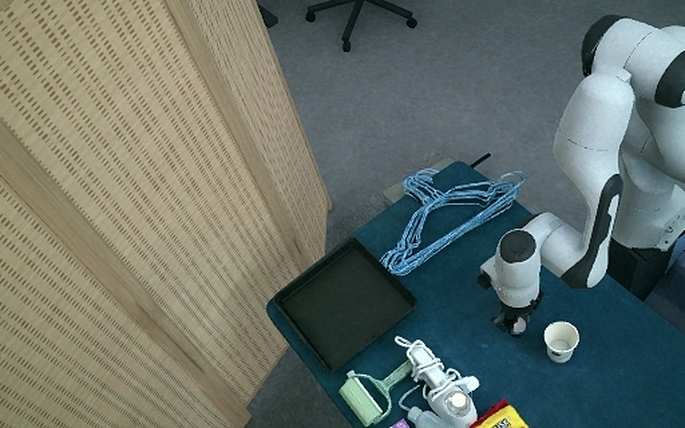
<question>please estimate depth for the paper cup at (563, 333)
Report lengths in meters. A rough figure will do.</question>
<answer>about 1.5 m</answer>
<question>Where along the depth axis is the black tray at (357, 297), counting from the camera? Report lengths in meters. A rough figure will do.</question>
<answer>about 1.7 m</answer>
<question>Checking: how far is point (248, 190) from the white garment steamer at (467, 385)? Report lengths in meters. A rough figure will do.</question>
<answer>about 0.9 m</answer>
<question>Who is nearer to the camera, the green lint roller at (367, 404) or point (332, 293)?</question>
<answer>the green lint roller at (367, 404)</answer>
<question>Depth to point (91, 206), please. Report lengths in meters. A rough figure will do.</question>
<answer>about 1.5 m</answer>
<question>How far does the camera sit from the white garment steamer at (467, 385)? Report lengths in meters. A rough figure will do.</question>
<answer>about 1.5 m</answer>
